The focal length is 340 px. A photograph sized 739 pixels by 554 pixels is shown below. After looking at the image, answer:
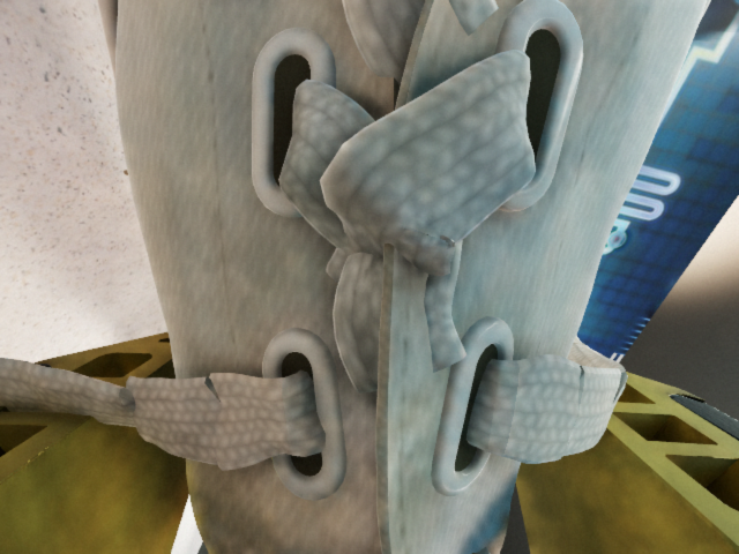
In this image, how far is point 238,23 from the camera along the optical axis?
39 mm

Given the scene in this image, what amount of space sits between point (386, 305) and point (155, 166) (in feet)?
0.124

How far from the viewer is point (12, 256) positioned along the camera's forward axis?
0.711 ft

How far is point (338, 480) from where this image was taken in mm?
39

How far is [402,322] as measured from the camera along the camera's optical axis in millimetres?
31

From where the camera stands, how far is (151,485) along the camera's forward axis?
6.5 cm

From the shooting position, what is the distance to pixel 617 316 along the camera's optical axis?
0.810 metres

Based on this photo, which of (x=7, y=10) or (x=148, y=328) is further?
(x=148, y=328)

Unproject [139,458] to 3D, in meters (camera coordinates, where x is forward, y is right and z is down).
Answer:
(0.061, -0.042, 0.033)

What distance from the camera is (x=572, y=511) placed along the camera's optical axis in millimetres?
61

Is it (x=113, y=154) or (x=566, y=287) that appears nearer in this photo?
(x=566, y=287)

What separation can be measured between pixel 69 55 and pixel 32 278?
15.3 centimetres

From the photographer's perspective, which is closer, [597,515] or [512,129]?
[512,129]

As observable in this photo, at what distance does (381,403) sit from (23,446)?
5.0 cm

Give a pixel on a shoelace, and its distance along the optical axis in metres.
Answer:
(562, 419), 0.039 metres

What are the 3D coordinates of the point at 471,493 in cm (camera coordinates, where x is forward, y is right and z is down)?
(4.2, 1.3, 2.7)

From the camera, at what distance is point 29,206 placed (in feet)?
0.724

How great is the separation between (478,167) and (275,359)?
0.102 feet
